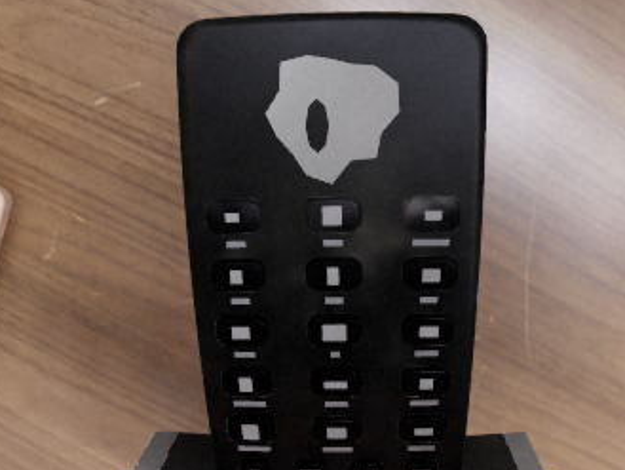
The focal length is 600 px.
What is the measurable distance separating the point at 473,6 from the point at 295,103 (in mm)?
177

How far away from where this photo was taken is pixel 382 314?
92mm

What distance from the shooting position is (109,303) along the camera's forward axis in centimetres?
26.6

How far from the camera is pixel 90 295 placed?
26.6cm

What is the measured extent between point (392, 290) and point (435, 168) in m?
0.020

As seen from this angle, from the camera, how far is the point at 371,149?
8.6 centimetres

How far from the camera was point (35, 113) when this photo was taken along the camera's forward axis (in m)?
0.250

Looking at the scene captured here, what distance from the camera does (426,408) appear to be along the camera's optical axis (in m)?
0.095

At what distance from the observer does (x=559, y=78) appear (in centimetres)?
23.2

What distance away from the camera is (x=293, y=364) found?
0.311ft

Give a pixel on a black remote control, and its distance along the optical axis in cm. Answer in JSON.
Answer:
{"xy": [297, 155], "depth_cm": 8.7}

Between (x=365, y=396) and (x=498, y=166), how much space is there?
0.172 metres

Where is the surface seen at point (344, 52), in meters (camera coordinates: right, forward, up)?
(0.004, 0.083, 0.026)

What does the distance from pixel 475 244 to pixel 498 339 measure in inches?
7.31

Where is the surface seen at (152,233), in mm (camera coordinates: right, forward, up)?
(-71, 258, 2)
